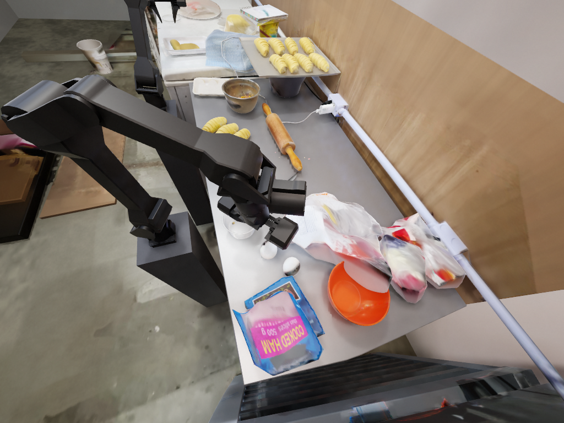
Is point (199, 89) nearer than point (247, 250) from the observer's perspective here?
No

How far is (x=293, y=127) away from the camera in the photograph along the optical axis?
36.09 inches

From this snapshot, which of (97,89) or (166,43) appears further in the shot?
(166,43)

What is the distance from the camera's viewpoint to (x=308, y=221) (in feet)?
1.774

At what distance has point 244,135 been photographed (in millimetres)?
803

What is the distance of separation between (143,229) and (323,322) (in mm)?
486

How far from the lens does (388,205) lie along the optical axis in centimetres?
74.0

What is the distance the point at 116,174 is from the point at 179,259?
31.3cm

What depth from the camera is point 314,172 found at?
2.574 ft

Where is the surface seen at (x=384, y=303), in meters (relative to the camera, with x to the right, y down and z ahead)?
(0.246, 0.220, 0.487)

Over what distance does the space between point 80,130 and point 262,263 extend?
45.4 cm

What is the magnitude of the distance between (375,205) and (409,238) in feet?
0.576

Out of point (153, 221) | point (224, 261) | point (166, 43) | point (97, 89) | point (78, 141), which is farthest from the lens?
point (166, 43)

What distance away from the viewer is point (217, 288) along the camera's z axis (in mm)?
1003

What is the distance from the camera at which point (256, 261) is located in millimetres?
579

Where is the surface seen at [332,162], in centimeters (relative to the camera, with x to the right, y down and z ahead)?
(20.5, -20.1, 82.6)

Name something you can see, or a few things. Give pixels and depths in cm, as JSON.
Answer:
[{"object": "orange plastic bowl", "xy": [347, 294], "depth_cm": 55.6}, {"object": "spiral notebook", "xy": [266, 15], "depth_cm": 106.2}]

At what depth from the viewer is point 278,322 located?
1.420 ft
